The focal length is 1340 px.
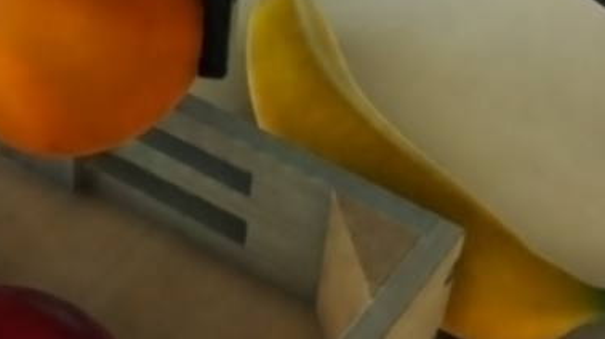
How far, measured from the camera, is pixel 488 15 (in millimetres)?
527

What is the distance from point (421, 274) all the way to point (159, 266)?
9.5 cm

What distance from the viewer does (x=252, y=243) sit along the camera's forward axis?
15.77 inches

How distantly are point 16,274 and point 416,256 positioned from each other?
0.124 metres

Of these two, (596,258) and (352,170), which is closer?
(352,170)

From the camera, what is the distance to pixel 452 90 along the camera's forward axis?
0.491 meters

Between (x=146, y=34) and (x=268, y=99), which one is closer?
(x=146, y=34)

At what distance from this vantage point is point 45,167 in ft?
1.401

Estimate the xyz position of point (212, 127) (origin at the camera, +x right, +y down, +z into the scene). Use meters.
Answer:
(-0.026, -0.012, 0.382)

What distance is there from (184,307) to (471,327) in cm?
8.4

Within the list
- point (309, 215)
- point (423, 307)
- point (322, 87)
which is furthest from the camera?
point (322, 87)

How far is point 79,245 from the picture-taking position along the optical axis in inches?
16.20

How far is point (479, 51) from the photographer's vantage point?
0.509 metres

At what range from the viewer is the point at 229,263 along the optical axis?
16.20 inches

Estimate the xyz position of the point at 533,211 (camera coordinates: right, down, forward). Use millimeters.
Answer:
(78, 14, 448)

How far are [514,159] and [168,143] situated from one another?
13.0 centimetres

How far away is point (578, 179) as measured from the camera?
0.461 meters
